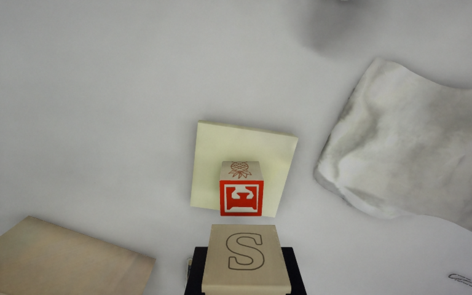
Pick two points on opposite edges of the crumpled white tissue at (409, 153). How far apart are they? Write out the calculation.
True span ≈ 11.4 cm
Endpoints: (386, 219), (434, 82)
Apparent span = √((434 - 386)² + (219 - 82)²) = 145 px
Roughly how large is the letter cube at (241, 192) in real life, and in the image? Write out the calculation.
True span ≈ 4.1 cm
Endpoints: (241, 161), (241, 216)
Apparent span = 216 - 161 = 55 px
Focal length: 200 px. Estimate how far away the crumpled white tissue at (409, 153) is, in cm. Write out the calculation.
Depth = focal length × true span / apparent span = 200 × 11.4 / 145 = 15.7 cm
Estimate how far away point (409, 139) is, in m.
0.15
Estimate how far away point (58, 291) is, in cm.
15.9
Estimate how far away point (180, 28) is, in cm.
13.2
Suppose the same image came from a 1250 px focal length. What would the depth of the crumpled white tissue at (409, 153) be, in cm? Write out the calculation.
Depth = focal length × true span / apparent span = 1250 × 11.4 / 145 = 98.3 cm
